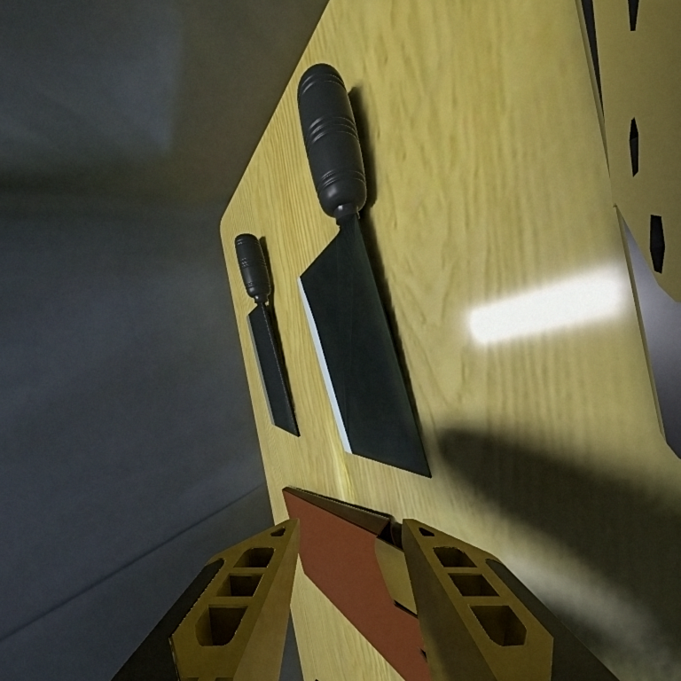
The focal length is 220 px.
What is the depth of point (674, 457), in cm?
8.6
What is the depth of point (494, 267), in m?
0.119
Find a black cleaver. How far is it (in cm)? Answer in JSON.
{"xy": [260, 286], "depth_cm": 28.4}
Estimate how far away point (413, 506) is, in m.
0.179
